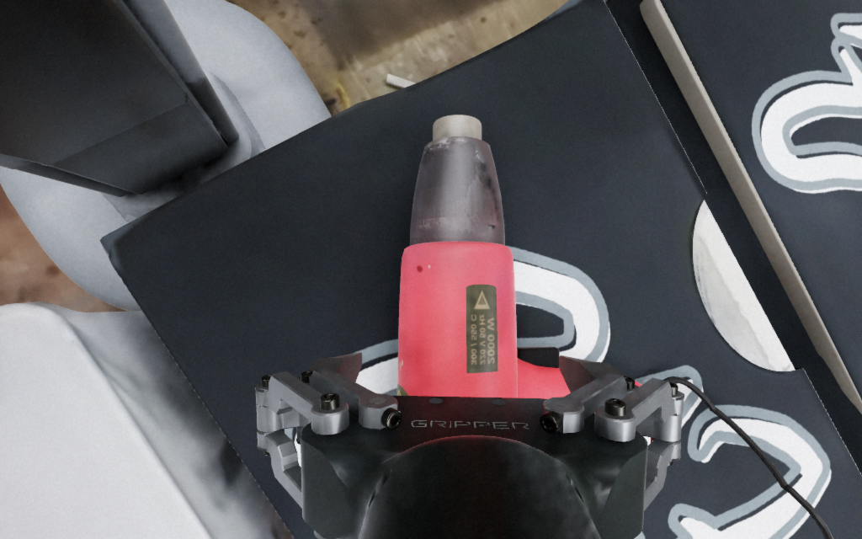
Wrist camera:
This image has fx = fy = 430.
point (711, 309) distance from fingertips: 0.259 m
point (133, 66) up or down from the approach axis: Up
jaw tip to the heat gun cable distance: 0.265 m
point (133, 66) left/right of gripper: Left
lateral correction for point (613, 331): Right
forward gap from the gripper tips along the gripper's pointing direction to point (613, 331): 0.111 m
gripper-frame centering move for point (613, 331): Right: 0.125 m, down: 0.016 m
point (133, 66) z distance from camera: 0.330 m
